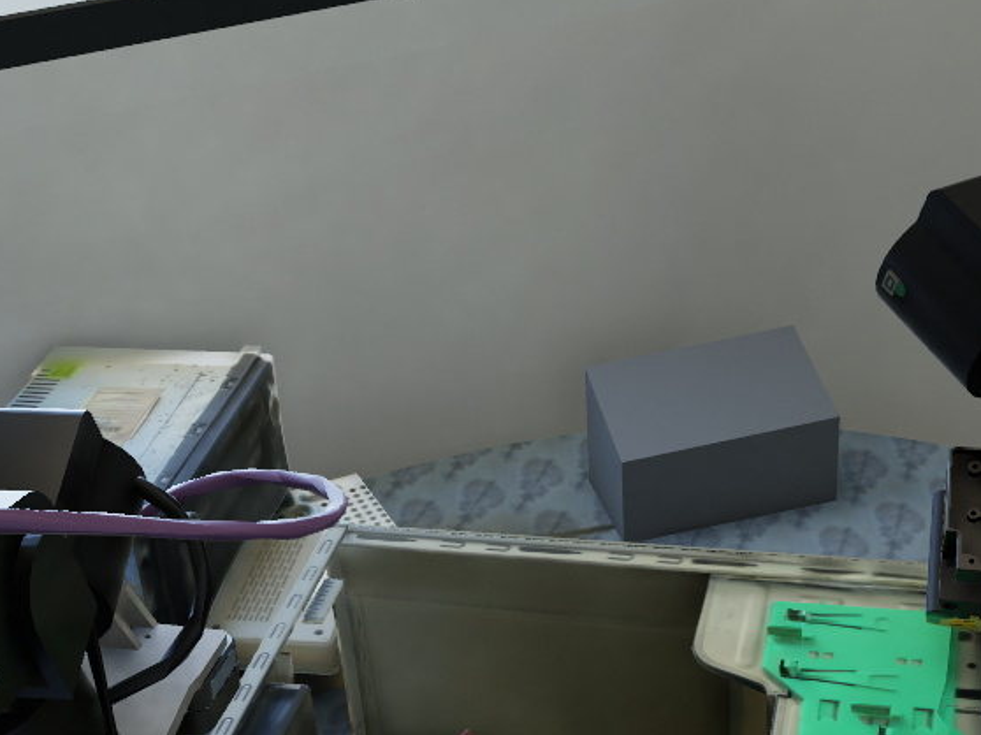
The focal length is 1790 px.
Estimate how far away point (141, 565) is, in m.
1.018
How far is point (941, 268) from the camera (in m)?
0.696
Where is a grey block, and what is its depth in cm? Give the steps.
Pixel: (653, 472)
Endpoints: (589, 459), (834, 408)
Apparent size = sqrt((834 - 589)^2 + (459 - 408)^2) = 250 px
Physical size: about 17.1 cm
Distance from the camera = focal length * physical size / apparent size = 1790 * 17.1 / 250 = 122.4 cm
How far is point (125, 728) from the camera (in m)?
0.680
